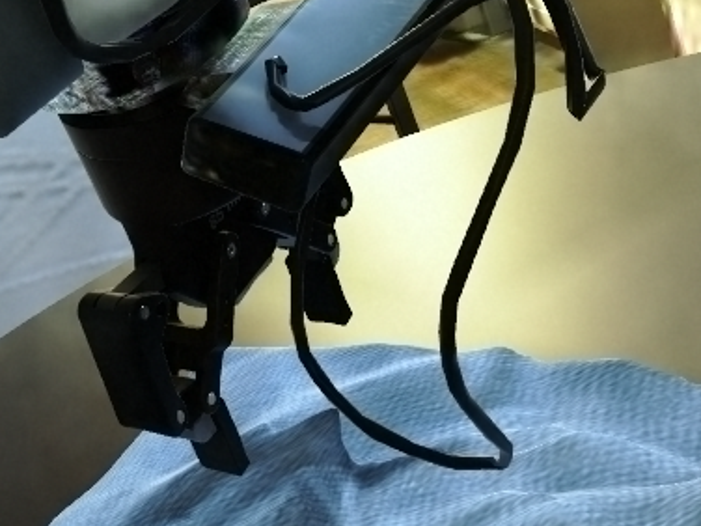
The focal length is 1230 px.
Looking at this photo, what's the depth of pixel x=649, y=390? Somewhere near 0.587 metres.
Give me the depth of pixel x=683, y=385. Pixel x=683, y=385 sits about 0.584 metres away.
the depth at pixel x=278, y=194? About 0.369 metres from the camera.
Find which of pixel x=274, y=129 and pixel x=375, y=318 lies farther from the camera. I think pixel x=375, y=318.
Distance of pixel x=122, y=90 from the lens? Roughly 0.404 metres.
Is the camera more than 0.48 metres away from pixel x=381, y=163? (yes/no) Yes
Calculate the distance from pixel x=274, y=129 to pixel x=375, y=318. My estimate is 0.443 metres.
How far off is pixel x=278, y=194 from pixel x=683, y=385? Around 0.282 metres.
